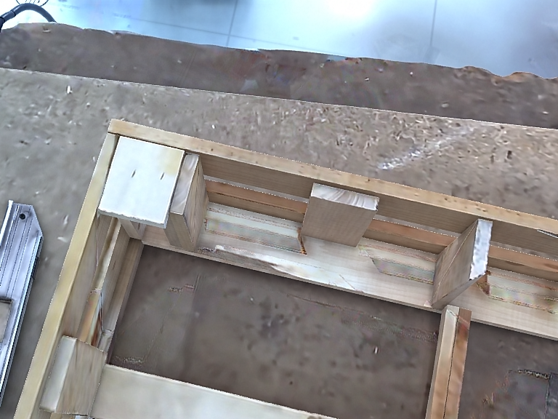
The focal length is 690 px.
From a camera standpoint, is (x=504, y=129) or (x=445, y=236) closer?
(x=445, y=236)

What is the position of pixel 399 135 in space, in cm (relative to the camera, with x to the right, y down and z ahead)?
(18.8, -11.5, 107.5)

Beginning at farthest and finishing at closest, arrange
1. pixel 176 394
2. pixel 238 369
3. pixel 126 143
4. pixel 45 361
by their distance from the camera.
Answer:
pixel 238 369 > pixel 176 394 > pixel 126 143 > pixel 45 361

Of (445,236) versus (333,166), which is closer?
(445,236)

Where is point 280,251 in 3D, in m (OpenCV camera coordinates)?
(0.002, 0.059, 0.966)

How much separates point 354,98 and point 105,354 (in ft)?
1.819

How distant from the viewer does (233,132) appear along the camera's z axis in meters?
1.066

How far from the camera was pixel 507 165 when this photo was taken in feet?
3.499

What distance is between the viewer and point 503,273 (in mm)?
969

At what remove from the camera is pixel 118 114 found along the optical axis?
42.04 inches

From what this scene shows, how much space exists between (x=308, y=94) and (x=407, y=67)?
6.87 inches

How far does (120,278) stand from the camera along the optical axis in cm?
94.7

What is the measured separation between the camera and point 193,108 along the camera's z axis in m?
1.076

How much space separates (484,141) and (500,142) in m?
0.026

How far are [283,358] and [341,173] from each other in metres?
0.305

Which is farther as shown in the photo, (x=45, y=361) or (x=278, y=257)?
(x=278, y=257)

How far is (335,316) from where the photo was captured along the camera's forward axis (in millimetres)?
987

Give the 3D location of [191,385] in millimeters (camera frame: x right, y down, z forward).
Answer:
(-115, 232, 906)

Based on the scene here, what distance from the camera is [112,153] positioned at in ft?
2.649

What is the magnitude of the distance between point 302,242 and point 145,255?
231 millimetres

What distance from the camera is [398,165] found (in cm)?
106.0

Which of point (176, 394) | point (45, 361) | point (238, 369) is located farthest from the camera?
point (238, 369)

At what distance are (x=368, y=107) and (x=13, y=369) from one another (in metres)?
0.663
